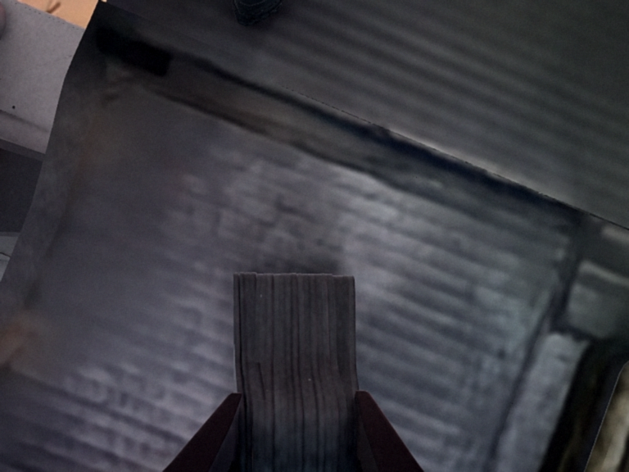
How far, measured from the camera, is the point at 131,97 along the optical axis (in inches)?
6.82

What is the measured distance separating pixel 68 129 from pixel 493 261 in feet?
0.553

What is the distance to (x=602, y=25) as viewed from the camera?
0.177 metres

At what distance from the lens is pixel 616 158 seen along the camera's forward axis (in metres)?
0.176

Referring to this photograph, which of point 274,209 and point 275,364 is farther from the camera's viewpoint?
point 274,209

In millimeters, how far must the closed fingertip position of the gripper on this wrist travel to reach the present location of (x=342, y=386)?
13

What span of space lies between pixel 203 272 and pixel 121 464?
79mm

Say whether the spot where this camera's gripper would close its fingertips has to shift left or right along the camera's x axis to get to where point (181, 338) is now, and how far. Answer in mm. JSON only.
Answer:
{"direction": "left", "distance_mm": 47}

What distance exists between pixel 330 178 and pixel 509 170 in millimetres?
68

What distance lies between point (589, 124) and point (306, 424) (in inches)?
6.03

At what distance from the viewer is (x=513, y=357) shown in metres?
0.178

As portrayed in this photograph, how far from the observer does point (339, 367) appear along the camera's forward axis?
127 mm

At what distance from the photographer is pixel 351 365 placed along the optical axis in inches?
5.02

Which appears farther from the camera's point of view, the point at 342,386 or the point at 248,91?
the point at 248,91

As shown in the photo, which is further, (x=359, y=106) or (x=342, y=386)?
(x=359, y=106)

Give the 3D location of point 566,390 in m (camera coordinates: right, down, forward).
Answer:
(0.095, 0.058, 0.176)

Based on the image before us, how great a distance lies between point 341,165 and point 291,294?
0.057 meters

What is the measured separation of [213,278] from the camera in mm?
181

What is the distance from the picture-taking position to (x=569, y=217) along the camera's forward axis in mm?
178

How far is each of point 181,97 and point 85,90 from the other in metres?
0.036

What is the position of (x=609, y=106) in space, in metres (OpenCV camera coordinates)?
(0.112, -0.049, 0.176)

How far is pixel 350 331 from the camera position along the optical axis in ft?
0.444

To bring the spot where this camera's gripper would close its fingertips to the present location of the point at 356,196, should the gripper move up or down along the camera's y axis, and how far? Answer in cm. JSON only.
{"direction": "up", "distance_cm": 5.8}

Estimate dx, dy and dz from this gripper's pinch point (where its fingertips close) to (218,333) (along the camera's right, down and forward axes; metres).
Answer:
(-0.033, -0.005, 0.066)

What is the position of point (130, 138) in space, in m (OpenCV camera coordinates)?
(-0.069, -0.037, 0.175)
